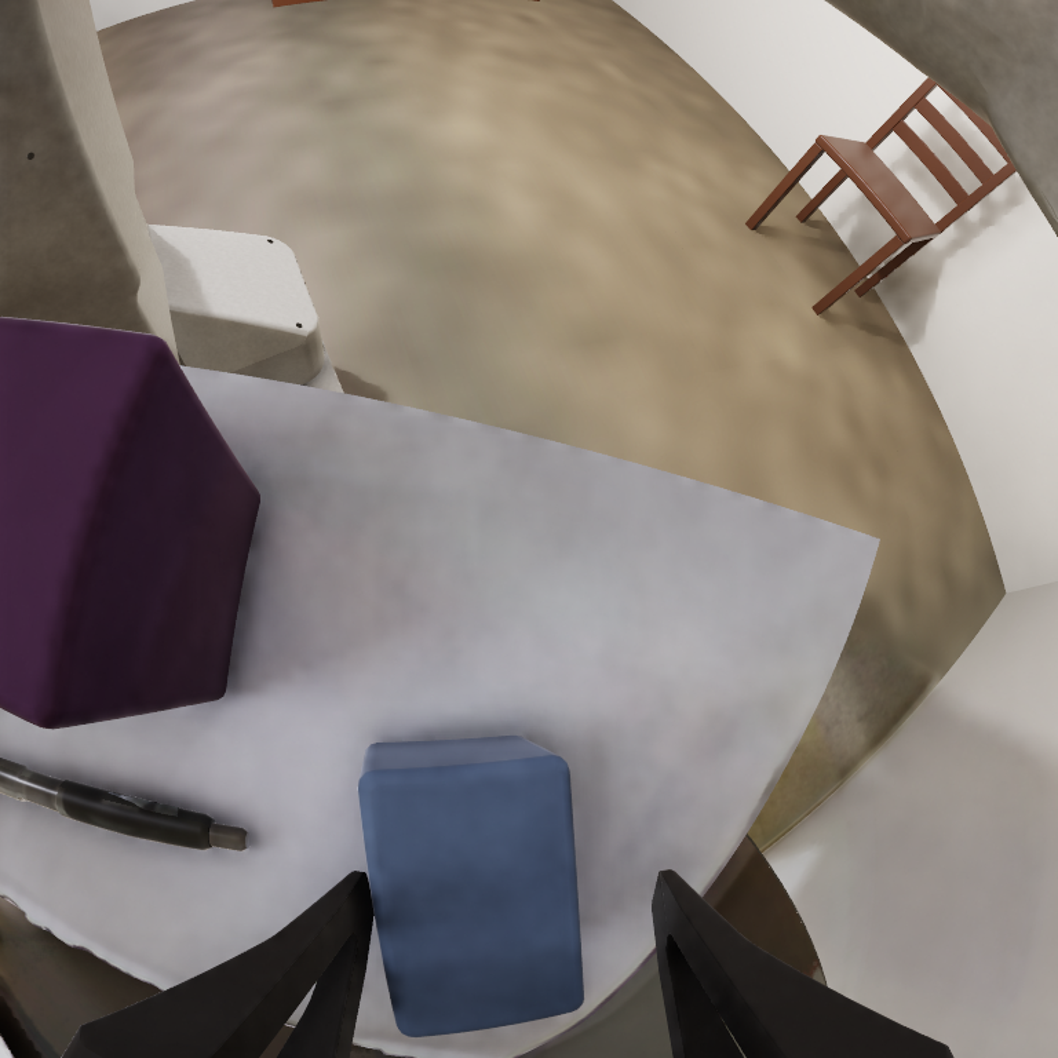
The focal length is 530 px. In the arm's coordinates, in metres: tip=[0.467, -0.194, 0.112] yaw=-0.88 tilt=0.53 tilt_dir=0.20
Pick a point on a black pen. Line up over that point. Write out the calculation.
Black pen: pixel (150, 818)
Going straight down, the gripper lands at: (482, 849)
Error right in the picture ≈ -0.096 m
Error up in the picture ≈ 0.003 m
Picture right, in the arm's axes = (cos(yaw), sin(yaw)) = (cos(-0.88), sin(-0.88)) = (0.637, -0.771)
Picture up, in the arm's axes = (-sin(yaw), cos(yaw)) = (0.771, 0.637)
Move = error right × picture right + error up × picture up = -0.096 × (0.637, -0.771) + 0.003 × (0.771, 0.637) = (-0.059, 0.076) m
Target = tip + move = (0.467, -0.194) + (-0.059, 0.076) = (0.408, -0.118) m
Distance to move = √((-0.059)² + 0.076²) = 0.096 m
Lined up already (within 0.02 m)? 0.096 ≥ 0.02, so no
